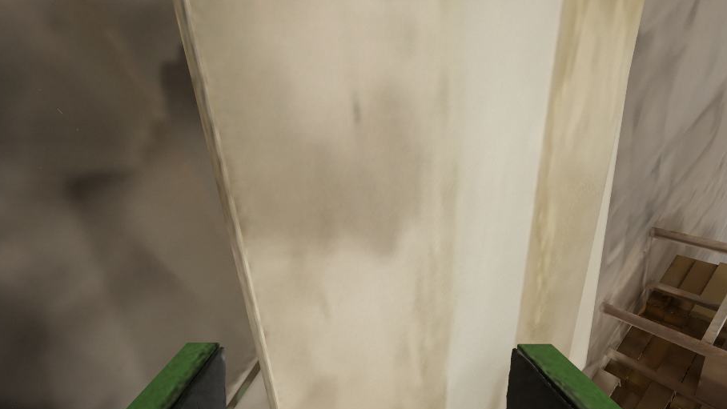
| the surface at (571, 110) from gripper fingertips | 18.0 cm |
| range to the surface at (396, 46) from gripper tips | 9.9 cm |
| the surface at (389, 386) camera range | 15.7 cm |
